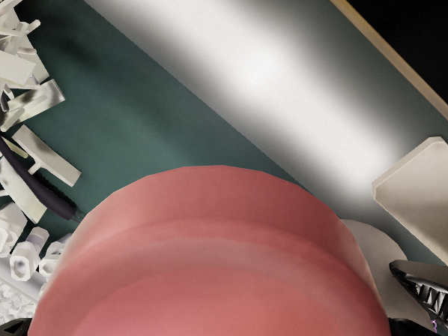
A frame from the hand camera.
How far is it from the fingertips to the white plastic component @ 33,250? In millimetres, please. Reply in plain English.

The white plastic component @ 33,250 sits 151 millimeters from the gripper's fingertips.

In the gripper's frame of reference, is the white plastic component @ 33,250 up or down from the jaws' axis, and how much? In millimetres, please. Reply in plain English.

The gripper's vertical error to the white plastic component @ 33,250, expressed in its own frame, is 59 millimeters down.

